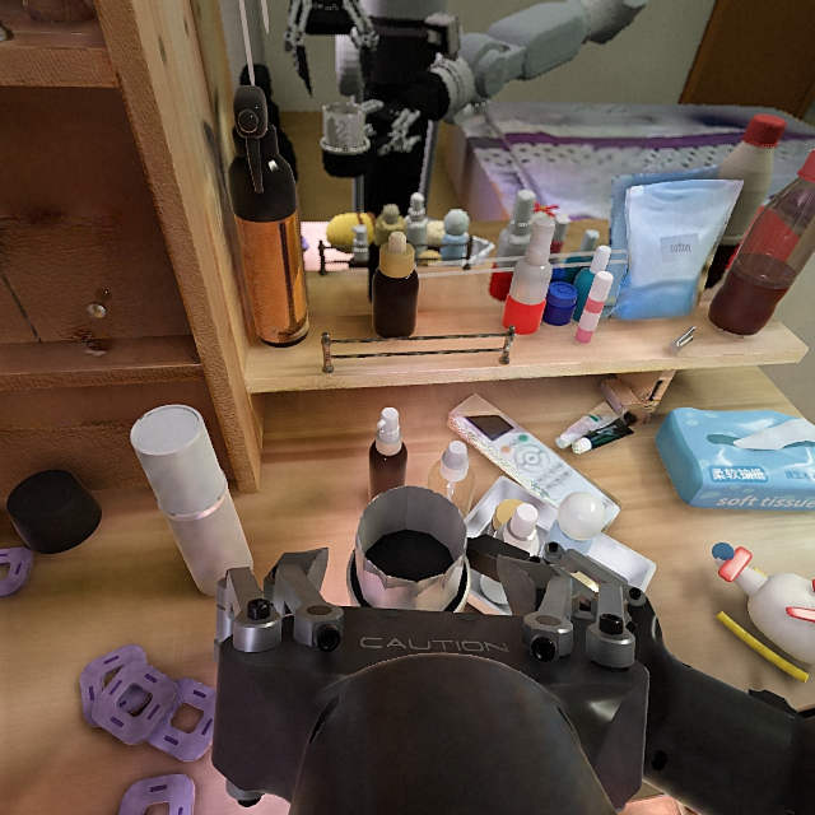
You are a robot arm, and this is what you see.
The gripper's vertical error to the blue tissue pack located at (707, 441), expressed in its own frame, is 31 millimetres up.
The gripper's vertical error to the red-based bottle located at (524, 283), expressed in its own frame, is 178 millimetres up.
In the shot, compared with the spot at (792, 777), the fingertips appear higher.
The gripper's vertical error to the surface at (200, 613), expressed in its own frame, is 98 millimetres down.
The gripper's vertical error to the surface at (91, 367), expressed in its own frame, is 93 millimetres up.
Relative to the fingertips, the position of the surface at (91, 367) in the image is higher.
